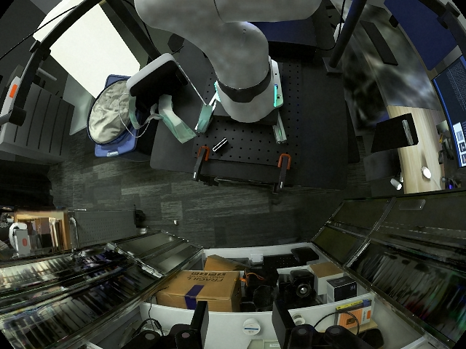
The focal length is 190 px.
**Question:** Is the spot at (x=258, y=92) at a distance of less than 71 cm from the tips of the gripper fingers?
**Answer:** yes

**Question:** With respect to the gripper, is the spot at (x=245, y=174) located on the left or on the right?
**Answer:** From the hand's current position, the spot at (x=245, y=174) is to the right.

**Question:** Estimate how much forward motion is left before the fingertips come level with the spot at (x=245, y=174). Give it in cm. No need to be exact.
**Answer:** The spot at (x=245, y=174) lies ahead of the gripper tips, along the gripper axis, by 40 cm.

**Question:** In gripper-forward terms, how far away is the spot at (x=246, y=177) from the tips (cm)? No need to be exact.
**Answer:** Counting only the direction the gripper points, the spot at (x=246, y=177) is ahead of the jaw tips by 40 cm.

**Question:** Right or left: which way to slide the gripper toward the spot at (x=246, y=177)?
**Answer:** The side of the gripper that the spot at (x=246, y=177) is on is the right.

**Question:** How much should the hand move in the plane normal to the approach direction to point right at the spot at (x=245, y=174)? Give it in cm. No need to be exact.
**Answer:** To center the spot at (x=245, y=174) on the tool axis, the gripper moves 3 cm right and 13 cm up.

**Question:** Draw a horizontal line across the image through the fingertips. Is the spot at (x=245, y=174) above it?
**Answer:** Yes.

